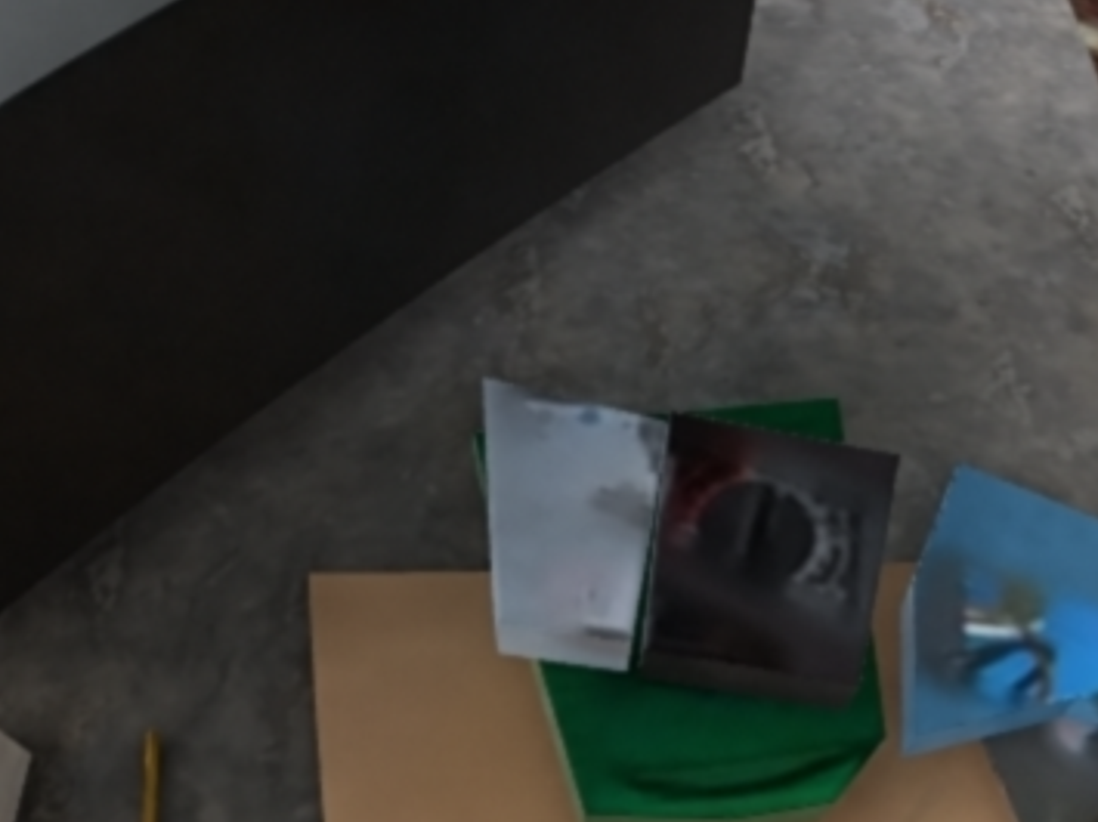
Q1. Before the grasp: does the small dark box at x=737, y=536 fit within a 5 inches grip aperture?
[A] Yes
[B] No
A1. [A] Yes

Q2. how long the pale grey rectangular packet in real life
[A] 9.0 inches
[B] 0.9 inches
[C] 4.1 inches
[D] 1.9 inches
A2. [C] 4.1 inches

Q3. would the pale grey rectangular packet be more than 2 inches across
[A] Yes
[B] No
A3. [A] Yes

Q4. How far into the scene is the small dark box at x=737, y=536, counting from the camera?
[A] 36.4 inches
[B] 16.9 inches
A4. [B] 16.9 inches

